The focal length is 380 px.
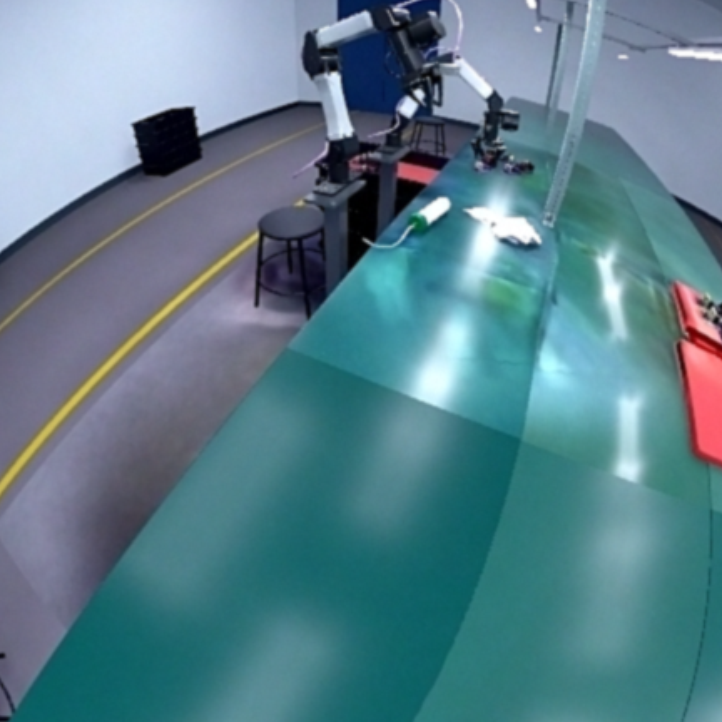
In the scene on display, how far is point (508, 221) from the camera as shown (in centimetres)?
96.4

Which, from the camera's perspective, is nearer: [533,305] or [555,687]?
[555,687]

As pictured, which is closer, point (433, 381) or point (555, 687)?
point (555, 687)

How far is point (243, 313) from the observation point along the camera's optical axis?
1795 millimetres

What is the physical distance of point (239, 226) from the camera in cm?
238.6

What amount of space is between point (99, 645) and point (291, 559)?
0.962 feet

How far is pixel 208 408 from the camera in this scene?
4.654 feet

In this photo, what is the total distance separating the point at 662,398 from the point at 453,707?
66.1cm

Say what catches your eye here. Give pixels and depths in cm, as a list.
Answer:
- red rectangular slab (712, 411): 53.7 cm
- metal post (569, 164): 86.5 cm
- white crumpled cloth (522, 231): 89.3 cm

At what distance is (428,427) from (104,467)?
132.6 cm

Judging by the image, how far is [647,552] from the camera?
39.8cm

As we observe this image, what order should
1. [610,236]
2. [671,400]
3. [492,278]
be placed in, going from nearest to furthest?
[671,400] < [492,278] < [610,236]

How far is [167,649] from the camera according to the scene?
31.2cm

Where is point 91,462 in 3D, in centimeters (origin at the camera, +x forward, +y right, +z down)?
(120.2, -108.2, 41.9)

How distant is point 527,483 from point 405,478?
0.18 metres

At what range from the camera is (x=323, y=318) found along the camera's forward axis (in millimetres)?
689

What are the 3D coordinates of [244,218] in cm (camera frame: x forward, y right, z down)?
(246.9, -82.8, -102.7)

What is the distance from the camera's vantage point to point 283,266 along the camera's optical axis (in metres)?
2.06
